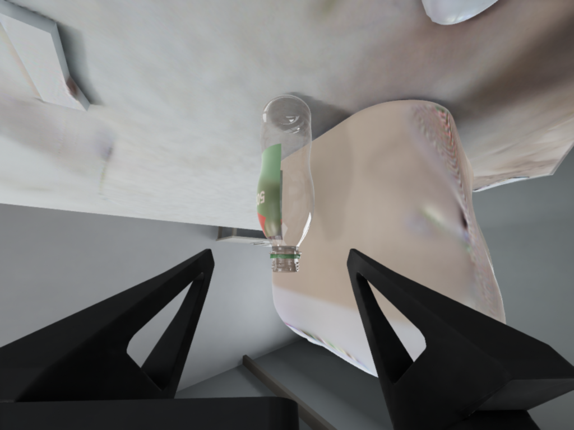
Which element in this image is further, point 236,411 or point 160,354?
point 160,354

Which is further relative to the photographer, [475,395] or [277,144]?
[277,144]

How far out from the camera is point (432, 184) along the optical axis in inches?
6.39

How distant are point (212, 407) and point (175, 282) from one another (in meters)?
0.056

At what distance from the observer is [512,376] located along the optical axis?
0.036 meters

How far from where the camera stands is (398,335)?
145 millimetres

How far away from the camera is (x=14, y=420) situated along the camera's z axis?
1.19 inches

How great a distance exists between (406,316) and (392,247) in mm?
114

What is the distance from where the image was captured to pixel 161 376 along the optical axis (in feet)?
0.243

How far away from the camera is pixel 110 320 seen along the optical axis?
49 mm

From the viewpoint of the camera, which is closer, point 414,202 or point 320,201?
point 414,202

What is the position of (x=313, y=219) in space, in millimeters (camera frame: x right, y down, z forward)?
(35, 6, 230)

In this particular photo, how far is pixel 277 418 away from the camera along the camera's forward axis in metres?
0.031

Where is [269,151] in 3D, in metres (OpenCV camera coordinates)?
(-0.018, -0.066, 0.179)

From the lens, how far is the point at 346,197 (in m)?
0.197

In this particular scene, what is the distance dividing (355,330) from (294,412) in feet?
0.562

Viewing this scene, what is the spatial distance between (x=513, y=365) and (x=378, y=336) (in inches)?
2.15
